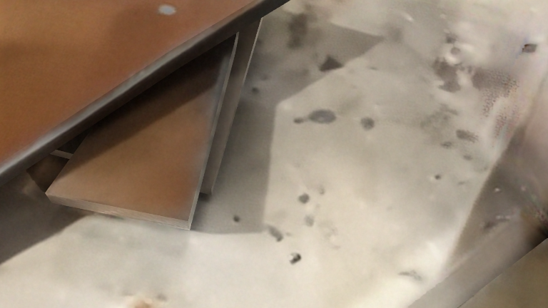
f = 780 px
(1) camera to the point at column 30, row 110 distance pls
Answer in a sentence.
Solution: It's 42.4 cm away.
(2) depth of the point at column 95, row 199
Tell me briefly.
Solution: Depth: 42.1 cm.
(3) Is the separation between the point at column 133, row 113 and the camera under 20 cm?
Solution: Nope.
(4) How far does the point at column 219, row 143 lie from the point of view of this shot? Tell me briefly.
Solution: 45.6 cm from the camera.
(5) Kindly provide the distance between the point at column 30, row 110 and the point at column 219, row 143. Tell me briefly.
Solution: Somewhere around 10.6 cm.
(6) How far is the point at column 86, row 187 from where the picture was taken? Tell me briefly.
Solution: Roughly 42.3 cm from the viewpoint.
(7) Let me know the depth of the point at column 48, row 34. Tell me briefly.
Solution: Somewhere near 44.9 cm.
